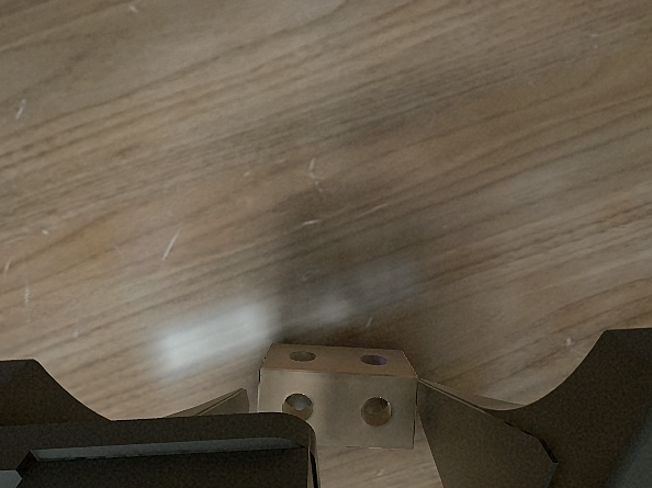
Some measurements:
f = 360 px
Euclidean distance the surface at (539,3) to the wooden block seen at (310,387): 8in
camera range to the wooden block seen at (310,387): 5in
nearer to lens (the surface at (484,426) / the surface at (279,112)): the surface at (484,426)
